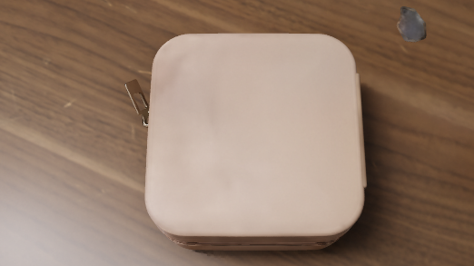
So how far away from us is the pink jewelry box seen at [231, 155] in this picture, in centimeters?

24.6cm

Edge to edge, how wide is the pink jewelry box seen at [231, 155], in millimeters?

98mm

